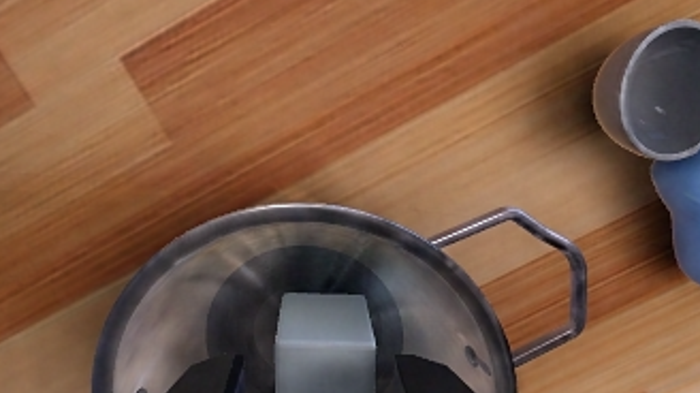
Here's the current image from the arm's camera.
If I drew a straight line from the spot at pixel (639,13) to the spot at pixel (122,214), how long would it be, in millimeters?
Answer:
roughly 170 millimeters
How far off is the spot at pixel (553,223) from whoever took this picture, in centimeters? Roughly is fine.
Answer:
roughly 14 centimeters
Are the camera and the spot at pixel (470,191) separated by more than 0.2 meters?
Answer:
no
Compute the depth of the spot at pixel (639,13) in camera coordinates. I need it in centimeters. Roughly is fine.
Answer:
roughly 13 centimeters
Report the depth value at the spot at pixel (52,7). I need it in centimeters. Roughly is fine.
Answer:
roughly 11 centimeters
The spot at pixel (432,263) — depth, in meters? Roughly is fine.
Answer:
roughly 0.09 meters
